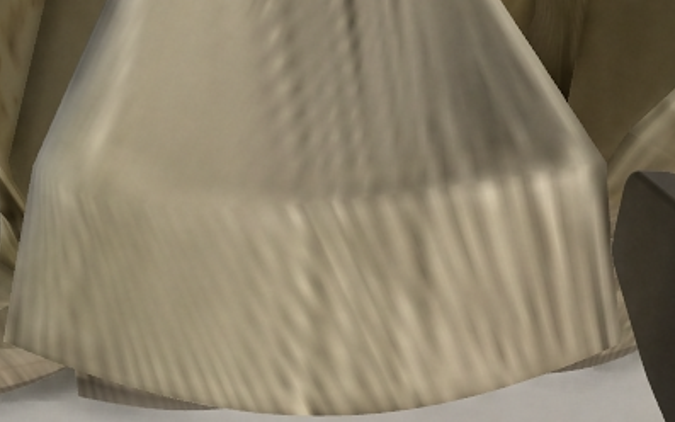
- estimated depth of the point at (429, 77): 6 inches
- Euclidean distance the point at (429, 77) to the point at (524, 9): 6 inches
- the point at (242, 279) depth estimate: 6 inches
- camera depth of the point at (524, 9): 11 inches
- camera range to the point at (181, 303): 6 inches
- viewer distance to the point at (417, 2): 6 inches
- the point at (14, 126) camera range: 14 inches
- the point at (592, 38) distance from viewpoint: 10 inches
